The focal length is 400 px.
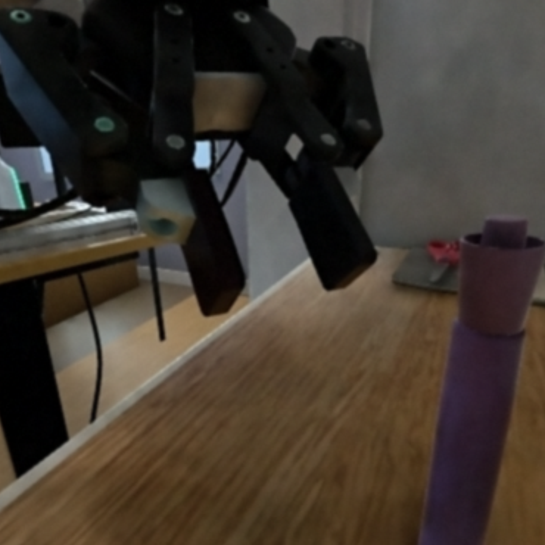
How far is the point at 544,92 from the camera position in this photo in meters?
0.453

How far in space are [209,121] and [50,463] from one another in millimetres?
182

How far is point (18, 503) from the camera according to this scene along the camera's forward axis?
15.5 cm

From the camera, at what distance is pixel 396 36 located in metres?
0.486

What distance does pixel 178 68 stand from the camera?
4.67 inches

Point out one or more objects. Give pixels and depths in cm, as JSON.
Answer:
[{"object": "purple marker", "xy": [473, 430], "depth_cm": 11.5}]

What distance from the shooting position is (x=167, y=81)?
11.6 centimetres

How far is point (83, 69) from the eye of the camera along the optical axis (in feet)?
0.428

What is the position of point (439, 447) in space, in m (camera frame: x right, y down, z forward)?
(0.046, 0.053, 0.124)

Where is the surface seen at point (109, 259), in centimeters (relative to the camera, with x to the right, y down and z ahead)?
(-32.6, -2.0, 71.7)

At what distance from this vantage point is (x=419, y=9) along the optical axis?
47.1cm

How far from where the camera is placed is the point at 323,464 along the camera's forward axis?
184 millimetres
